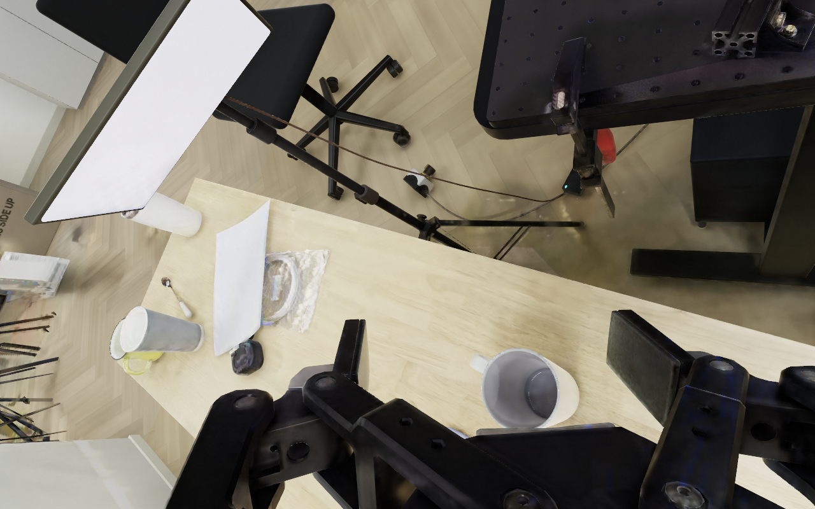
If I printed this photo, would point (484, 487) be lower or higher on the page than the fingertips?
lower

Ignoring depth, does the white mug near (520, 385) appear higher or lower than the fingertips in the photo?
lower

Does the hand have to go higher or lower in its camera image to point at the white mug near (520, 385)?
down

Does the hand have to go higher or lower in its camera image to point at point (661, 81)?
up

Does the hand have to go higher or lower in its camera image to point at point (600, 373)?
down

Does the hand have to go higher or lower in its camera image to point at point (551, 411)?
down

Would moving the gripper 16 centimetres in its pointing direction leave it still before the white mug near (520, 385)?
yep

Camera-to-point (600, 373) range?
54 centimetres

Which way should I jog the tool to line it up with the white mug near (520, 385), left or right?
right

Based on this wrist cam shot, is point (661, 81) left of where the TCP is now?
nope

